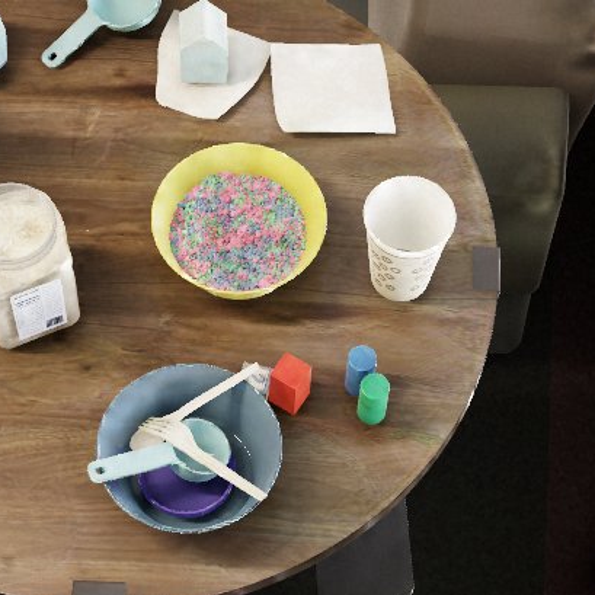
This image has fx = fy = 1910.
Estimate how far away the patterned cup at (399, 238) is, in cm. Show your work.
True size: about 7.8 cm
Edge pixels: (368, 238), (448, 238)
Size in the image = 448 - 368 = 80 px
Distance = focal length * true size / size in the image = 1910 * 7.8 / 80 = 186.2 cm
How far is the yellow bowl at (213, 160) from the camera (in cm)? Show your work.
True size: about 16.7 cm
Edge pixels: (181, 161), (296, 276)
Size in the image = sqrt((296 - 181)^2 + (276 - 161)^2) = 163 px
Distance = focal length * true size / size in the image = 1910 * 16.7 / 163 = 195.7 cm
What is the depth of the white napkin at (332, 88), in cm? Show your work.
True size: about 12.6 cm
Edge pixels: (272, 88), (388, 88)
Size in the image = 388 - 272 = 116 px
Distance = focal length * true size / size in the image = 1910 * 12.6 / 116 = 207.5 cm
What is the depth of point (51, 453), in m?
1.855
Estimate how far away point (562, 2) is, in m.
2.561
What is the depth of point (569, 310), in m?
3.148
